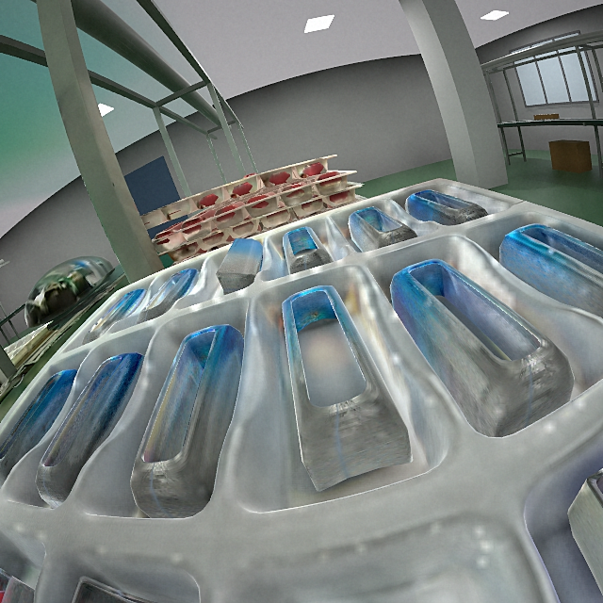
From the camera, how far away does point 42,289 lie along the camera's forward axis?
75.1 centimetres

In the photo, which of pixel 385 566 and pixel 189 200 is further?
pixel 189 200

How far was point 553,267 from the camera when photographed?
3.44 inches

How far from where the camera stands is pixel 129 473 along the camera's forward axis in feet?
0.26

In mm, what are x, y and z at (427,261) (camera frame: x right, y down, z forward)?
(49, -16, 114)

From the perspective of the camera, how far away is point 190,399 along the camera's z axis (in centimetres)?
11.5

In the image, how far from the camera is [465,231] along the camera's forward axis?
13.2 cm

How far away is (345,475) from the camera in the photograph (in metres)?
0.07

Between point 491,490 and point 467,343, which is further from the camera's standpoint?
point 467,343

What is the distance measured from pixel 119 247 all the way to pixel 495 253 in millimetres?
401

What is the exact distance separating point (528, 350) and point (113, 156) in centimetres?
45.7

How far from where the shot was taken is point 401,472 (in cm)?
6.7

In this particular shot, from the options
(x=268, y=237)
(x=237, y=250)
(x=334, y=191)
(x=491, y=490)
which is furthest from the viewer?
(x=334, y=191)

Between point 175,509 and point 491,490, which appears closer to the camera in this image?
point 491,490

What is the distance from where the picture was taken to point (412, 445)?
0.237ft

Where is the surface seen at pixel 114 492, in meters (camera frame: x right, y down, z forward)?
(-0.056, 0.057, 0.070)

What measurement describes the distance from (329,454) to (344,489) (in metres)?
0.01

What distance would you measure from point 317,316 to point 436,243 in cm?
6.5

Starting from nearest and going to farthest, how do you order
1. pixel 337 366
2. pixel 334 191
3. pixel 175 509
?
1. pixel 175 509
2. pixel 337 366
3. pixel 334 191

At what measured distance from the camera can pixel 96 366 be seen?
0.14 m

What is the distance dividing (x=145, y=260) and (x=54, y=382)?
0.26 metres

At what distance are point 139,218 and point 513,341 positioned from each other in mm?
428

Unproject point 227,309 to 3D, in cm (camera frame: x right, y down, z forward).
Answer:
(-3.4, 0.4, 14.2)
